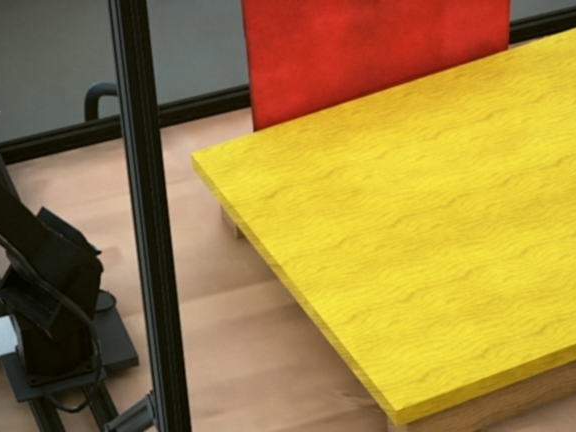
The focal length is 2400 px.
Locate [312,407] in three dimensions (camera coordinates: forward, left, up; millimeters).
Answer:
(2293, -23, -183)

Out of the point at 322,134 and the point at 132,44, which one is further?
the point at 322,134

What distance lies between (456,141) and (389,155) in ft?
0.239

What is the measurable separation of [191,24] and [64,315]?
2.019m

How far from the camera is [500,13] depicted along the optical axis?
8.514 ft

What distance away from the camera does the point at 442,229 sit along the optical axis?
2.367 metres

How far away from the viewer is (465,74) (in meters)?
2.579

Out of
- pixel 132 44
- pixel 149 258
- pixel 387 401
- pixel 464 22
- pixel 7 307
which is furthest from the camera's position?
pixel 464 22

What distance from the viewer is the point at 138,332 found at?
239.5 cm

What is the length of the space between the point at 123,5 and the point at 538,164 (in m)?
0.859

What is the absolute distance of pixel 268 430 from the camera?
227.0cm

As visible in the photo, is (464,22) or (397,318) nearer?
(397,318)

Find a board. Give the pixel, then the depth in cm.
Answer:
[554, 182], 241.8 cm

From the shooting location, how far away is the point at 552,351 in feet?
7.260

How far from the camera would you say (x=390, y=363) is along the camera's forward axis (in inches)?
87.08

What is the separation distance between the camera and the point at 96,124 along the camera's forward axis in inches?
104.60

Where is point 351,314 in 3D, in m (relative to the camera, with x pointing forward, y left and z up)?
(2.271, -0.060, -0.093)

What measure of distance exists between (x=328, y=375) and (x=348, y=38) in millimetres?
395
